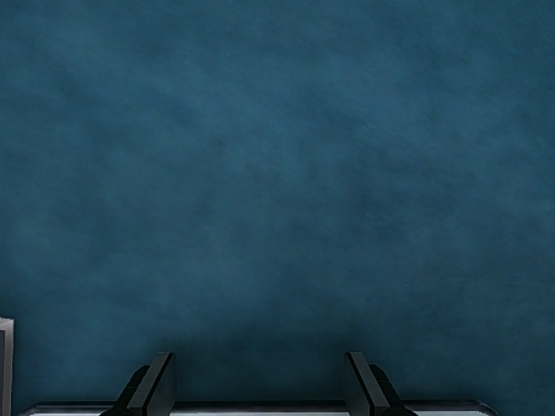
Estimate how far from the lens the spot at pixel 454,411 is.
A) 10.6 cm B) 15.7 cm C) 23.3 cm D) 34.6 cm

B) 15.7 cm

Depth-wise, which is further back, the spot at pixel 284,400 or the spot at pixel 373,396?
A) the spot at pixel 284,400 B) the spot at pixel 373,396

A) the spot at pixel 284,400

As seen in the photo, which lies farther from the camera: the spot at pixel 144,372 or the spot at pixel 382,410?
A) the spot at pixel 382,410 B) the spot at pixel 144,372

B) the spot at pixel 144,372

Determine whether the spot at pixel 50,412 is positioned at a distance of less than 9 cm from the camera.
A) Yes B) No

B) No

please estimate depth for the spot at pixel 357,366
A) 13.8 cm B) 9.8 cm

A) 13.8 cm

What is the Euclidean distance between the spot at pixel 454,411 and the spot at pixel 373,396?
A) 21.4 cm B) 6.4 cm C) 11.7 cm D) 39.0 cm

B) 6.4 cm

